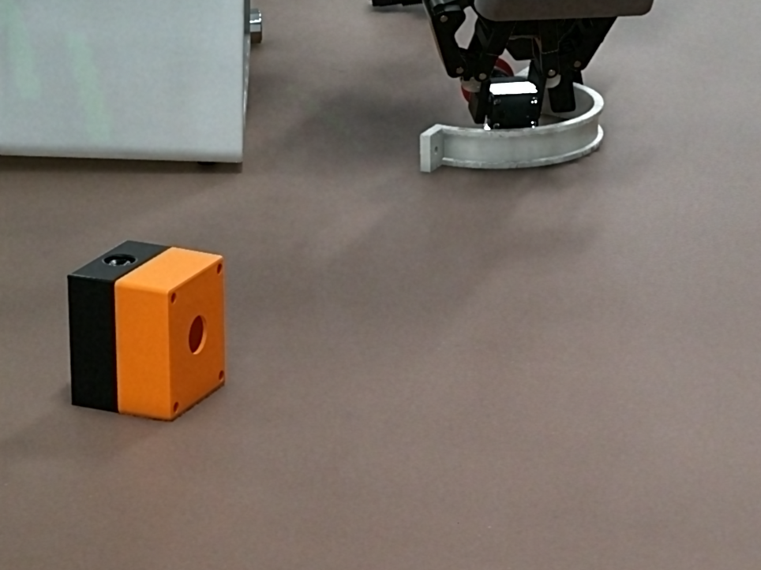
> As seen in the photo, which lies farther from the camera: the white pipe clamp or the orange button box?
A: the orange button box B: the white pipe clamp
B: the white pipe clamp
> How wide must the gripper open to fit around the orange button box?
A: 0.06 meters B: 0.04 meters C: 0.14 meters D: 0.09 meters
D: 0.09 meters
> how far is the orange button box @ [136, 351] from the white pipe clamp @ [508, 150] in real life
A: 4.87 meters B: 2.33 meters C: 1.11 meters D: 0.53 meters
D: 0.53 meters
